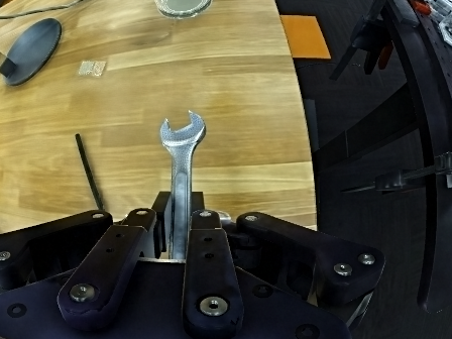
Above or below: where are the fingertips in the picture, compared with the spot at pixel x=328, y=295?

above

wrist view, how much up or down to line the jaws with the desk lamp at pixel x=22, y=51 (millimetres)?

188 millimeters up

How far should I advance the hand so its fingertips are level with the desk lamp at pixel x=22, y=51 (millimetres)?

around 204 millimeters

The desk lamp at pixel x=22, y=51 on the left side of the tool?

yep

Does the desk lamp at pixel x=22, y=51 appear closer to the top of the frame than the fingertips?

yep

